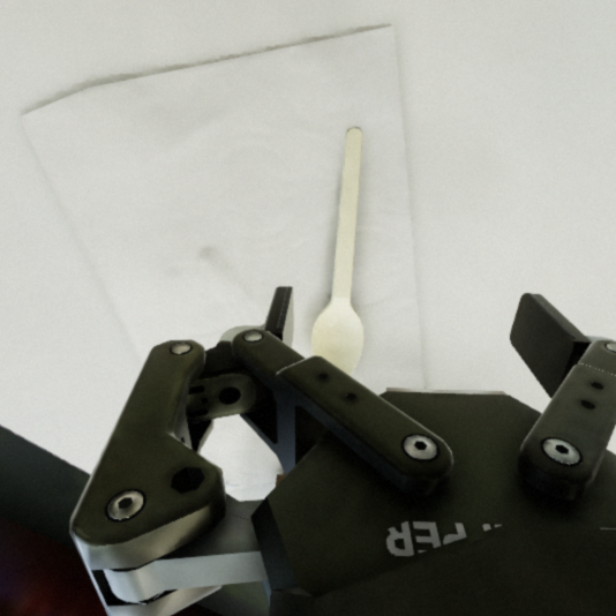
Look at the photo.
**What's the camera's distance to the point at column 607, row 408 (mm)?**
80 mm.

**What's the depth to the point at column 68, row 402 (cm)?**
28.2 cm.

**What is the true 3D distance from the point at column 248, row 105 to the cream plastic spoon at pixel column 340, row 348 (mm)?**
144 mm.

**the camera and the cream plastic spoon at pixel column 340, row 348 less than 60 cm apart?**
Yes.

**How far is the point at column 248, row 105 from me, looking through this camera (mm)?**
199 mm.

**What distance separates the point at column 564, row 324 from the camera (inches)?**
5.0 in.

